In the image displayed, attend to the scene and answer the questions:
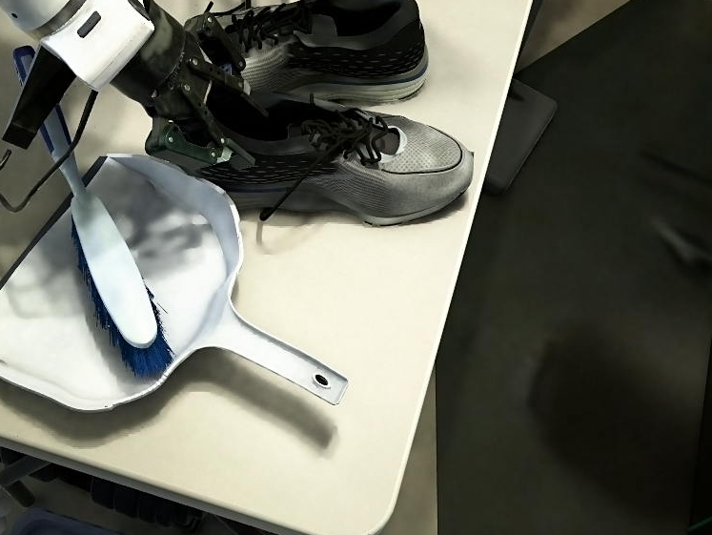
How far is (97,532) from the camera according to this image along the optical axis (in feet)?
4.720

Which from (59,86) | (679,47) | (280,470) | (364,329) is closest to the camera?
(59,86)

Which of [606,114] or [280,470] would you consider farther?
[606,114]

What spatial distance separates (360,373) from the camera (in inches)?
35.19

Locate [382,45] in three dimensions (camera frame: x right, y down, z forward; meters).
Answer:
(0.026, -0.216, 0.949)

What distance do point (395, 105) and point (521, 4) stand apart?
8.10 inches

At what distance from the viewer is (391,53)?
0.960 meters

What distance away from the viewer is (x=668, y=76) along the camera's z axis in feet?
7.011

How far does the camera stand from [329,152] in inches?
34.28

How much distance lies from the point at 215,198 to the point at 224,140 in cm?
9.5

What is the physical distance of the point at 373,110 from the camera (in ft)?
3.337

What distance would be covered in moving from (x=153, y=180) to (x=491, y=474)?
1.007 m

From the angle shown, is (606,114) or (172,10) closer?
(172,10)

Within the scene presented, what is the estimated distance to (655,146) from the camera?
2057 millimetres

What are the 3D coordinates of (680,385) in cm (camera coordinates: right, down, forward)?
(61.0, 22.3, 183.5)

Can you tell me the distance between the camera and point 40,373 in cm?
86.3

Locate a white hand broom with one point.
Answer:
(111, 271)

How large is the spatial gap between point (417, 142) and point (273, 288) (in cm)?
19.6
